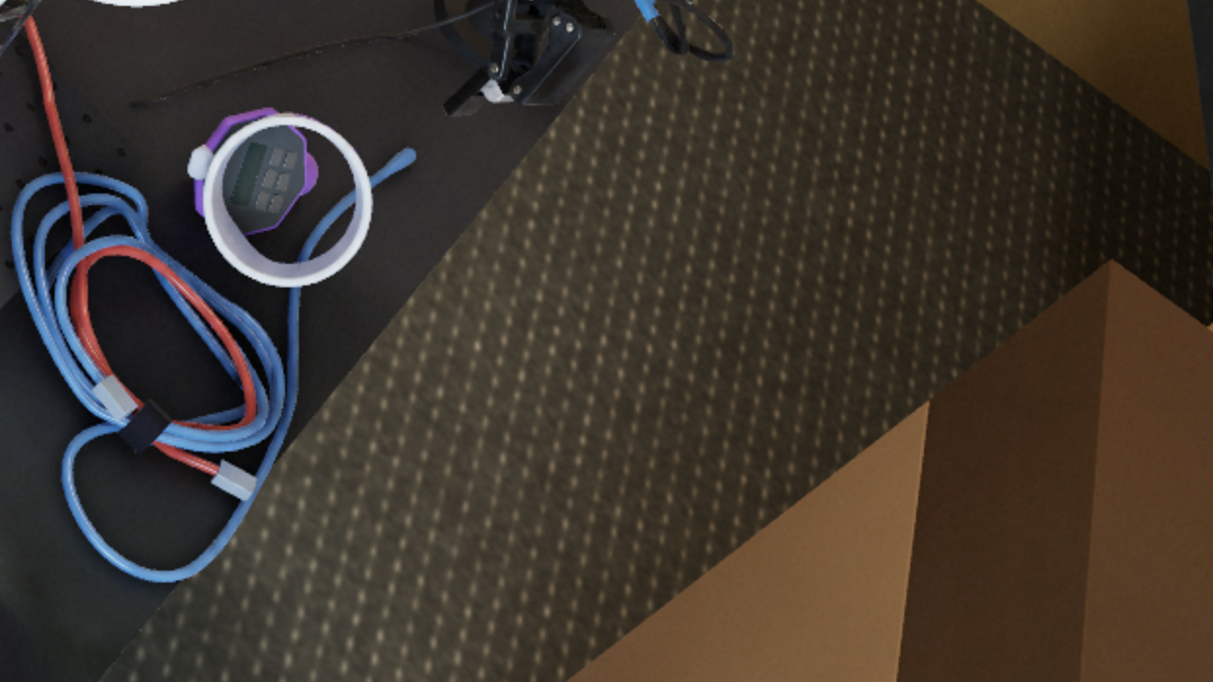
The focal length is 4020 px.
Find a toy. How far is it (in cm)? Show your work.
Location: (256, 149)
Edges: (223, 253), (339, 136)
Size in pixels = √((339 − 223)² + (253 − 136)²) = 165 px
Physical size ≈ 8.8 cm
Depth = focal length × physical size / size in pixels = 4020 × 8.8 / 165 = 214.4 cm
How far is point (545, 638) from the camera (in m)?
3.21
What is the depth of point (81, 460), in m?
2.02
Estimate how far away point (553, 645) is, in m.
3.21
